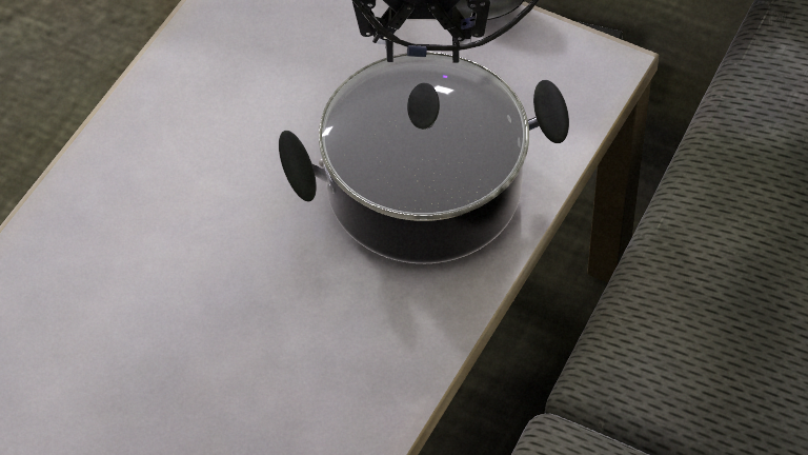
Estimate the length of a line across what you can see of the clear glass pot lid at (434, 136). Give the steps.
Physical size: about 23.3 cm
Endpoints: (319, 136), (529, 136)
Size in pixels = 529 - 319 = 210 px
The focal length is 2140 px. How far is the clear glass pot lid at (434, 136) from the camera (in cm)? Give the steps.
Distance from the camera = focal length * physical size / size in pixels = 2140 * 23.3 / 210 = 237.4 cm
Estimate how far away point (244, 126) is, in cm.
253.3
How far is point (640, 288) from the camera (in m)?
2.409
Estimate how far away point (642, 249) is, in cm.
244.6
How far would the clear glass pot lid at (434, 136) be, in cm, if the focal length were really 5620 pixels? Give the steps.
Distance from the camera = focal length * physical size / size in pixels = 5620 * 23.3 / 210 = 623.6 cm
